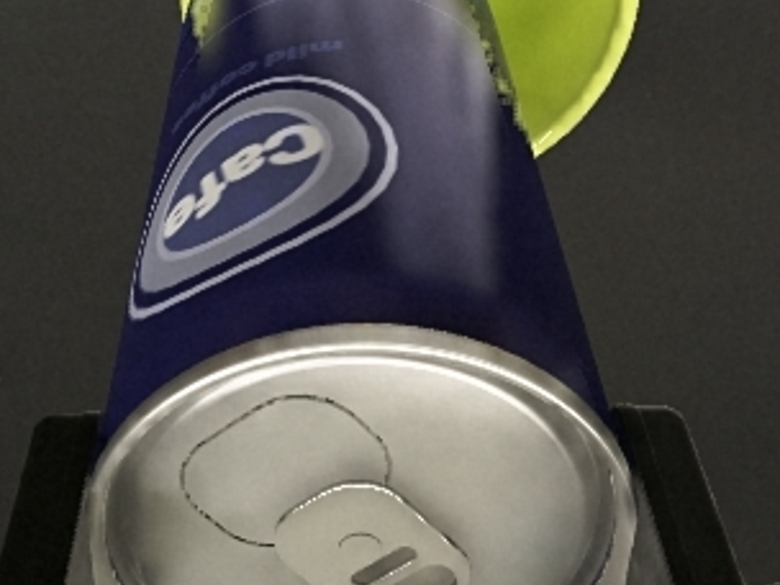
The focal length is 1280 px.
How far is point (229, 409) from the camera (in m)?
0.11
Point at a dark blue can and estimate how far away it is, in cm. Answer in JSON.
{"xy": [306, 322], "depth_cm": 10.8}
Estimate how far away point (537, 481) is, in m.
0.12
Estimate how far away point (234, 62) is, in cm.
15.5
